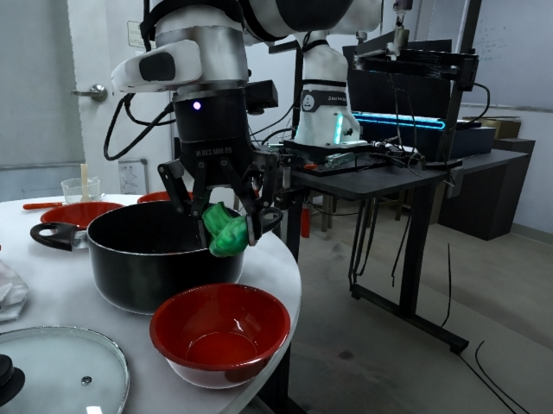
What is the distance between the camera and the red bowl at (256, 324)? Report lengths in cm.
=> From the lens, the red bowl at (256, 324) is about 47.3cm away.
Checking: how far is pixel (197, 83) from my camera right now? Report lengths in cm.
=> Pixel (197, 83) lies at roughly 33.6cm from the camera.
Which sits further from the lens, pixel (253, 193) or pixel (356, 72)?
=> Depth comparison of pixel (356, 72) and pixel (253, 193): the farther is pixel (356, 72).
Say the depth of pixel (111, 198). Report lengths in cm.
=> Relative to the camera, pixel (111, 198) sits at a depth of 101.4cm.
